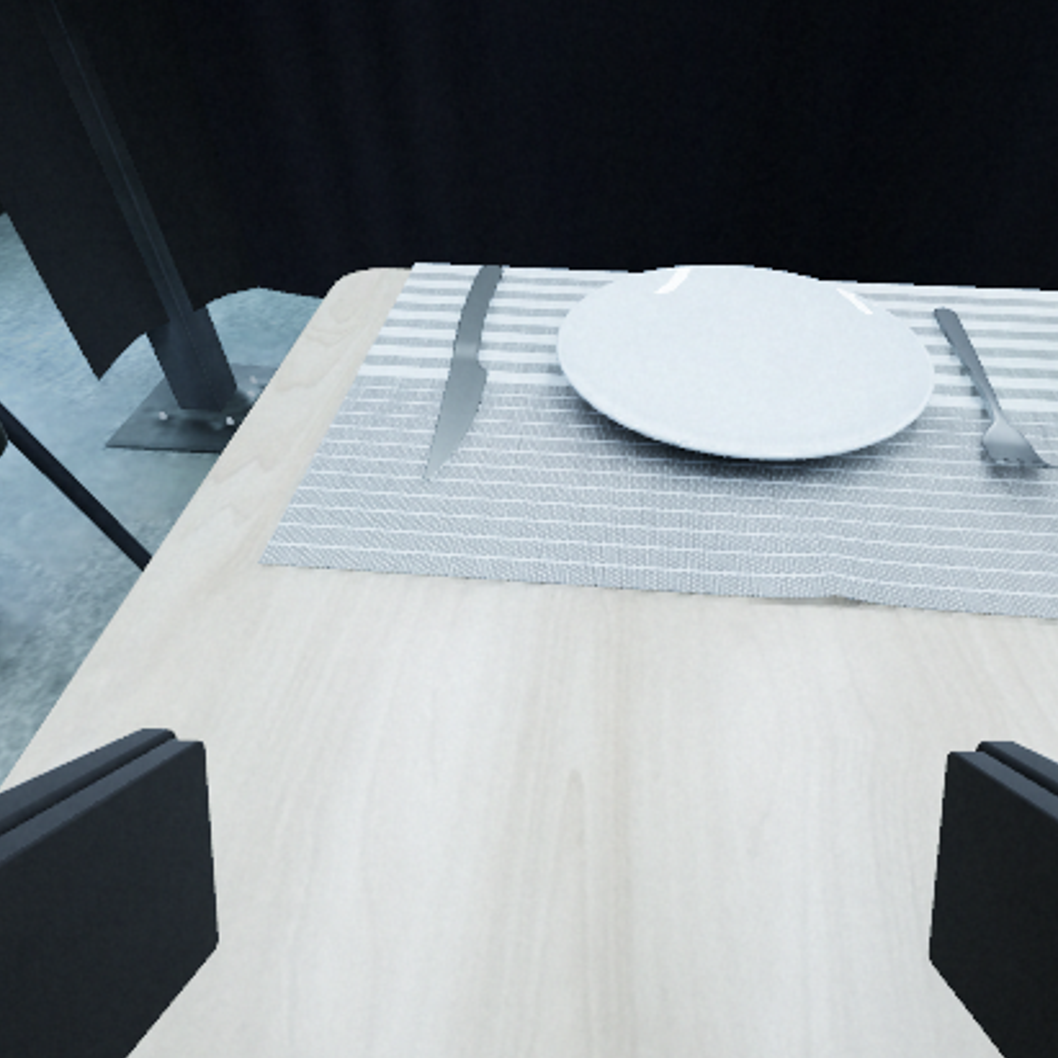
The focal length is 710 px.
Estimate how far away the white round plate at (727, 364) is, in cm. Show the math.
Physical span: about 20.1 cm
Edge pixels: (556, 348), (933, 375)
Span in the image = sqrt((933 - 556)^2 + (375 - 348)^2) = 378 px
Depth = focal length * physical span / span in the image = 710 * 20.1 / 378 = 37.8 cm
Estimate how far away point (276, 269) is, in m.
1.398
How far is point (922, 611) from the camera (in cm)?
29.1
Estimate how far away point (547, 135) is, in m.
1.133
